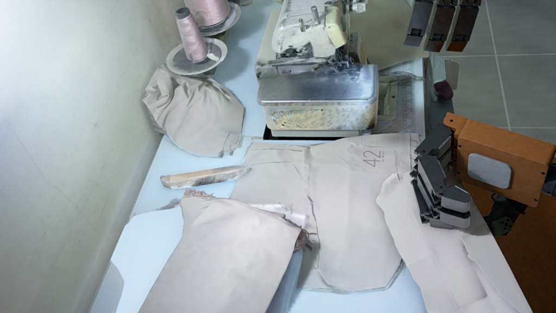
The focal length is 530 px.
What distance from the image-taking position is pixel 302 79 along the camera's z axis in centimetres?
102.4

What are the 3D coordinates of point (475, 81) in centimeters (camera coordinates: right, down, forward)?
(82.0, -31.3, 222.3)

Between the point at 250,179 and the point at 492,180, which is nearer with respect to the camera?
the point at 492,180

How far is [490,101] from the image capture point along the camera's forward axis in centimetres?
212.6

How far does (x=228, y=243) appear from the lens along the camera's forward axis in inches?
32.22

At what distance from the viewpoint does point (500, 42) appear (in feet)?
7.789

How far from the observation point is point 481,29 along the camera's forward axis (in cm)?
245.9

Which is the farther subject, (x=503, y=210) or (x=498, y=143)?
(x=503, y=210)

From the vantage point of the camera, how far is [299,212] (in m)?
0.924

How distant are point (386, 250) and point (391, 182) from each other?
0.372ft

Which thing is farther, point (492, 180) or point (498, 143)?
point (492, 180)

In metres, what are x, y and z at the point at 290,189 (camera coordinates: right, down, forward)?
(0.022, 0.060, 0.958)

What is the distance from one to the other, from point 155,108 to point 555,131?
1.548 meters

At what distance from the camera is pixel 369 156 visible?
98.1 centimetres

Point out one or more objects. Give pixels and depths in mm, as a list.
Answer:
- thin pink thread cone [196,44]: 1085 mm

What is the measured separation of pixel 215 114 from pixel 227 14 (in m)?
0.246

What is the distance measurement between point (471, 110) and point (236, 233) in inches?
61.26

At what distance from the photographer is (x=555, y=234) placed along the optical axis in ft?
4.348
